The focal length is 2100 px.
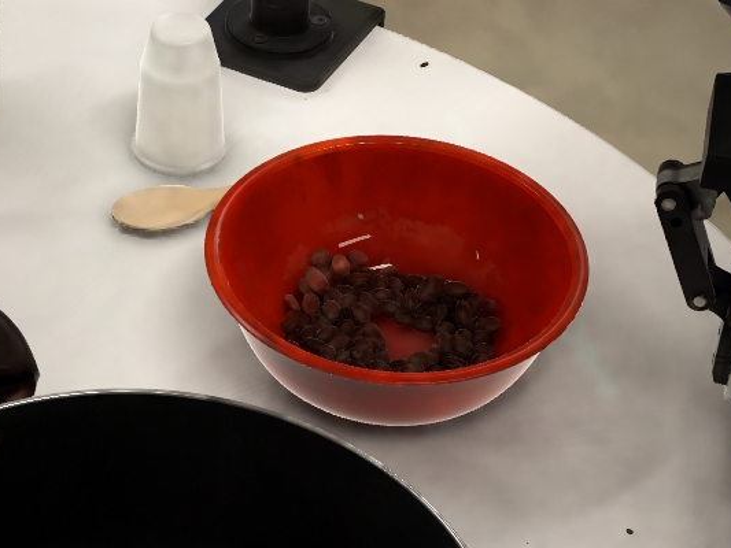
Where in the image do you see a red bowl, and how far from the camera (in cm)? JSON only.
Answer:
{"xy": [442, 204], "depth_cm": 94.9}

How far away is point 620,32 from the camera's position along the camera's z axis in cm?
242.6

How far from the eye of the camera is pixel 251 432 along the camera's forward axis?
74.3 centimetres

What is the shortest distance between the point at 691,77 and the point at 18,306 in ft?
5.075

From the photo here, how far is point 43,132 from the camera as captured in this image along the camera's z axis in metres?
1.025

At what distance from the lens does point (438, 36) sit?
7.865ft

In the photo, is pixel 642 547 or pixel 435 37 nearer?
pixel 642 547

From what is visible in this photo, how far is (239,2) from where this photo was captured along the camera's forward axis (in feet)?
3.615

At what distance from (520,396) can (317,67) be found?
24.7 cm

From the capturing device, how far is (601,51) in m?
2.394

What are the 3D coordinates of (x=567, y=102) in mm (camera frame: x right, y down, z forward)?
(222, -190, 2315)

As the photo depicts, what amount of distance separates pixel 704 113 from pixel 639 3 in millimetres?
219

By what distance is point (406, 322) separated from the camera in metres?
0.923

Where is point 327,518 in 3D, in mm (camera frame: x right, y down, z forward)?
(-14, 88, 751)

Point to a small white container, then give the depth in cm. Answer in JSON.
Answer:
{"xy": [191, 122], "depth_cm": 98.9}

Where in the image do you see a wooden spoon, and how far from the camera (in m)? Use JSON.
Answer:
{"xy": [165, 214], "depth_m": 0.978}

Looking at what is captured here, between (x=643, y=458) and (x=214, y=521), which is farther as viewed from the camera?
(x=643, y=458)

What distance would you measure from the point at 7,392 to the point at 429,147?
263 mm

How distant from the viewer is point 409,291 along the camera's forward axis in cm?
93.0

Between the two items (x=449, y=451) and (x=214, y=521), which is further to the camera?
(x=449, y=451)
